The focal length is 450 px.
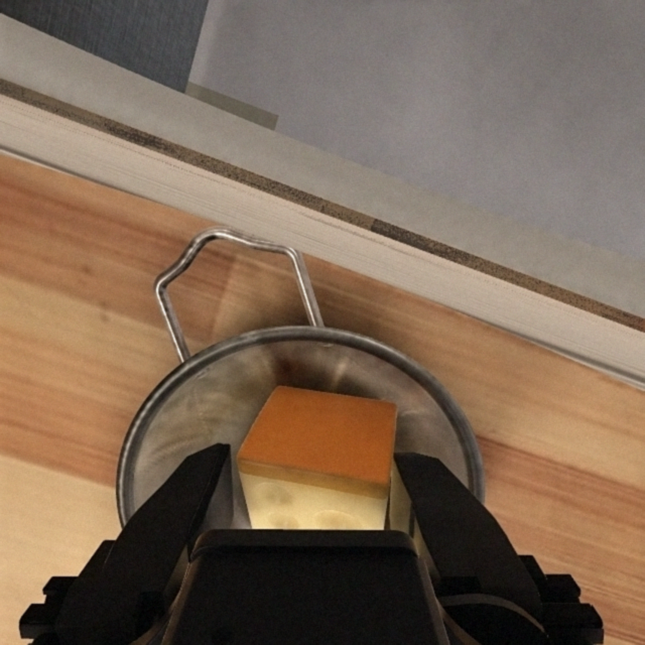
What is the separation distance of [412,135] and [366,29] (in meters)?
0.140

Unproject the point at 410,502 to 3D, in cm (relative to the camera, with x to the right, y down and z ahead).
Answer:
(1.9, 3.9, 9.7)

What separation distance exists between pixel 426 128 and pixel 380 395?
1.819 feet

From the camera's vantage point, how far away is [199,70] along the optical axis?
58.4cm

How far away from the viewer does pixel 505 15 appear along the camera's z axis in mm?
568

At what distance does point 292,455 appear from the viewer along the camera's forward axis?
109 millimetres

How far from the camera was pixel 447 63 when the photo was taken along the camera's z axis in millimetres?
582

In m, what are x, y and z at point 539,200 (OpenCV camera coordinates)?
(0.298, -0.168, 0.623)

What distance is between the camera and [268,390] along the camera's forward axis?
0.460 feet

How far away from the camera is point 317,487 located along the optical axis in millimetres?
109

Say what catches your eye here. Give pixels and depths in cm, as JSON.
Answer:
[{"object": "cheese wedge", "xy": [290, 461], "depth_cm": 10.7}]

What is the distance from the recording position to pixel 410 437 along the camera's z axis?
0.455 ft

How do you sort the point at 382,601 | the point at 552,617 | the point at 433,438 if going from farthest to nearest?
the point at 433,438 > the point at 552,617 > the point at 382,601

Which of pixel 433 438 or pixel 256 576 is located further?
pixel 433 438

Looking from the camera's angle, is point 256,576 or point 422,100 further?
point 422,100

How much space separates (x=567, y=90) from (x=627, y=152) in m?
0.118

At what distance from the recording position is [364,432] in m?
0.117
